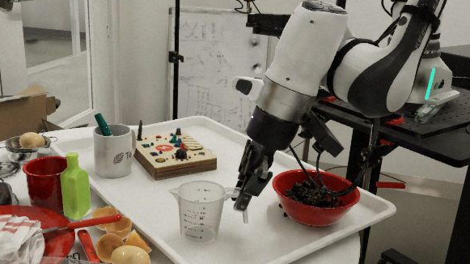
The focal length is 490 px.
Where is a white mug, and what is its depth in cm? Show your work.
Position in the image: (105, 147)
Opposite edges: (114, 123), (114, 178)
Size in pixels = 178 - 123 = 55 px
Real size ~ 12.5 cm
Distance = focal length * real size / size in pixels = 490 * 12.5 / 55 = 111.4 cm
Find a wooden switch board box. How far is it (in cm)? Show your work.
Position in the image: (162, 164)
Opposite edges: (136, 159), (204, 147)
Size in pixels = sqrt((204 - 136)**2 + (159 - 147)**2) = 69 px
Real size ~ 15.8 cm
Distance = focal length * real size / size in pixels = 490 * 15.8 / 69 = 112.2 cm
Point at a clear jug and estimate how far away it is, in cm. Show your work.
Position in the image: (205, 194)
Opposite edges: (192, 243), (206, 180)
Size in pixels = sqrt((206 - 192)**2 + (243 - 180)**2) = 65 px
Real size ~ 11.1 cm
Distance = focal length * real size / size in pixels = 490 * 11.1 / 65 = 83.7 cm
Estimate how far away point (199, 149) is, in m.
1.132
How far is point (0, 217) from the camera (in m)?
0.713
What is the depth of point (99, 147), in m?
1.018
